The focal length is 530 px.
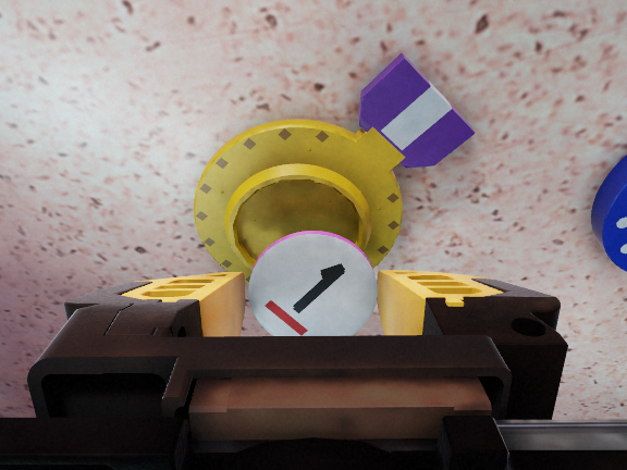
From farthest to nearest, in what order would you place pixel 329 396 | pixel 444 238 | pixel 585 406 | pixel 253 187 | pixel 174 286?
1. pixel 585 406
2. pixel 444 238
3. pixel 253 187
4. pixel 174 286
5. pixel 329 396

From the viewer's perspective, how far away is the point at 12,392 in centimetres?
25.0

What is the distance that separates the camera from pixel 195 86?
0.518 ft

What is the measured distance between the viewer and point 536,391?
0.300ft

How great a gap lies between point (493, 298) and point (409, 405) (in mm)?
40

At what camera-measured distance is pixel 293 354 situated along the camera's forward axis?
0.254ft

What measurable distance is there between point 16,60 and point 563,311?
0.714 feet

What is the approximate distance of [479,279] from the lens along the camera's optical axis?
0.133m

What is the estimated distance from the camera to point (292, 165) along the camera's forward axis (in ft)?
0.536

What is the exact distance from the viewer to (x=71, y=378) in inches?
3.20

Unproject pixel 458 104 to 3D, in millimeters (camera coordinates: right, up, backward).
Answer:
(45, 40, -162)

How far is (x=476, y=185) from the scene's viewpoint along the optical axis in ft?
0.593

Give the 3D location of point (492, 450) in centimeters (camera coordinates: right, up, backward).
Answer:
(2.1, -2.6, -6.3)

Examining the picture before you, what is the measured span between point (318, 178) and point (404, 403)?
0.102 m

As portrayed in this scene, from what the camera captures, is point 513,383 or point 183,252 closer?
point 513,383

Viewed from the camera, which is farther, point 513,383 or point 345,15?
point 345,15

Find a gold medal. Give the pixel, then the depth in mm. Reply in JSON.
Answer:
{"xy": [273, 170], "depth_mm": 164}

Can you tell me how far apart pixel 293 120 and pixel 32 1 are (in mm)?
78
